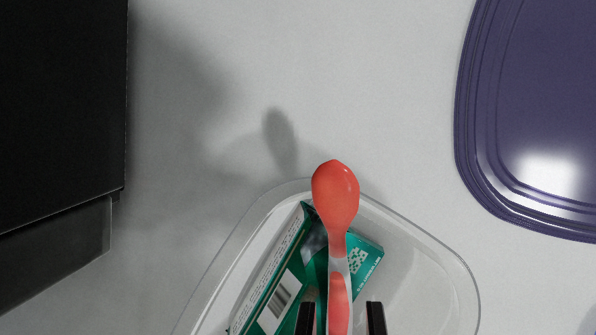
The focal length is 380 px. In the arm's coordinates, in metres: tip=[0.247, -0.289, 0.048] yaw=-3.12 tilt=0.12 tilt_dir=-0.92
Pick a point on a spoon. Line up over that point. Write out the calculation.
Spoon: at (341, 189)
Going straight down, the gripper lands at: (348, 274)
Gap right in the picture ≈ -0.001 m
Gap up in the picture ≈ 0.050 m
Picture right, in the arm's axes = (cos(yaw), sin(yaw)) = (cos(-3.12), sin(-3.12)) = (-1.000, -0.022)
Picture up, in the arm's axes = (-sin(yaw), cos(yaw)) = (0.022, -1.000)
Move = gap right · picture right + gap up · picture up = -0.001 · (-1.000, -0.022) + 0.050 · (0.022, -1.000) = (0.002, -0.050) m
New position = tip + move = (0.247, -0.289) + (0.002, -0.050) = (0.249, -0.339) m
Length of the move = √(0.002² + (-0.050)²) = 0.050 m
Lined up before moving (within 0.02 m)? 0.050 ≥ 0.02, so no
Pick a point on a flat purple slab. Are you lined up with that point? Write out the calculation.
Flat purple slab: at (570, 164)
Going straight down, the gripper lands at: (348, 274)
Gap right in the picture ≈ 0.122 m
Gap up in the picture ≈ 0.050 m
Picture right, in the arm's axes = (cos(yaw), sin(yaw)) = (cos(-3.12), sin(-3.12)) = (-1.000, -0.022)
Picture up, in the arm's axes = (-sin(yaw), cos(yaw)) = (0.022, -1.000)
Move = gap right · picture right + gap up · picture up = 0.122 · (-1.000, -0.022) + 0.050 · (0.022, -1.000) = (-0.121, -0.053) m
New position = tip + move = (0.247, -0.289) + (-0.121, -0.053) = (0.126, -0.342) m
Length of the move = √((-0.121)² + (-0.053)²) = 0.132 m
Lined up (within 0.02 m)? 0.132 ≥ 0.02, so no
